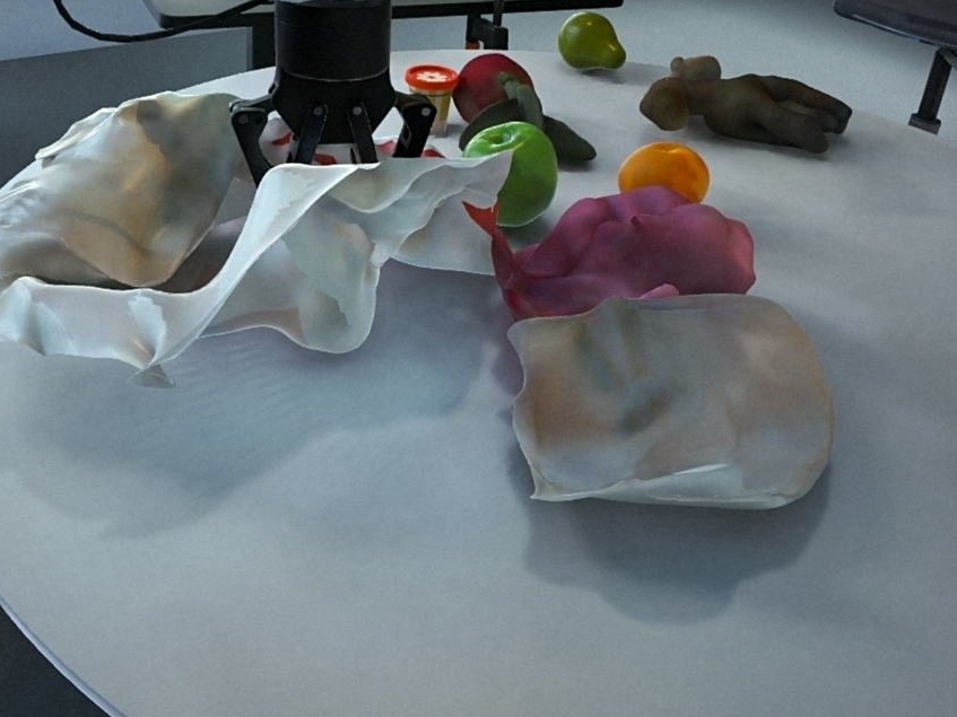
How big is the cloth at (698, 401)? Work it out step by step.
Real size ≈ 19.2 cm
Edge pixels: (513, 401), (832, 401)
Size in pixels = 832 − 513 = 319 px
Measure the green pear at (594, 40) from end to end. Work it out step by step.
Real size ≈ 6.7 cm
Edge pixels: (558, 40), (617, 40)
Size in pixels = 617 − 558 = 59 px
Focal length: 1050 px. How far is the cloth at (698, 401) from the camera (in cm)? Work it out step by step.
Distance = focal length × real size ÷ size in pixels = 1050 × 19.2 ÷ 319 = 63.2 cm
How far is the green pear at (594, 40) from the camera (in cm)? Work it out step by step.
Distance = focal length × real size ÷ size in pixels = 1050 × 6.7 ÷ 59 = 119.2 cm
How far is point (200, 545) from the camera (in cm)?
53.5
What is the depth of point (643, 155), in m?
0.863
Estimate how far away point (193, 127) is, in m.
0.767
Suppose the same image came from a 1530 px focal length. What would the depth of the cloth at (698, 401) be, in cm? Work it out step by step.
Distance = focal length × real size ÷ size in pixels = 1530 × 19.2 ÷ 319 = 92.1 cm
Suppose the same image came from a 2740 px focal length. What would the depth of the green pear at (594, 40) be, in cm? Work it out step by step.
Distance = focal length × real size ÷ size in pixels = 2740 × 6.7 ÷ 59 = 311.2 cm
